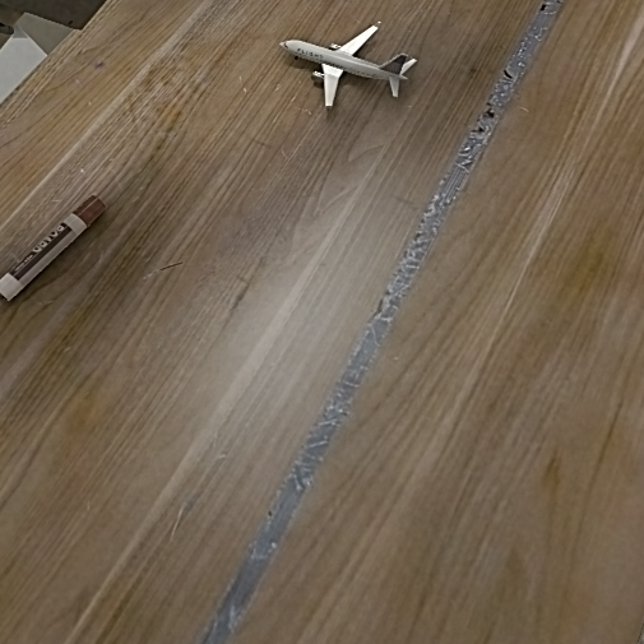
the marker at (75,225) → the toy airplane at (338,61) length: 31.1 cm
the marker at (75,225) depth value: 69.1 cm
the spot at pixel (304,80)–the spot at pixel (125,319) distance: 31.7 cm
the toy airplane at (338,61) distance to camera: 75.8 cm
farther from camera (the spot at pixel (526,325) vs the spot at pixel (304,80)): the spot at pixel (304,80)
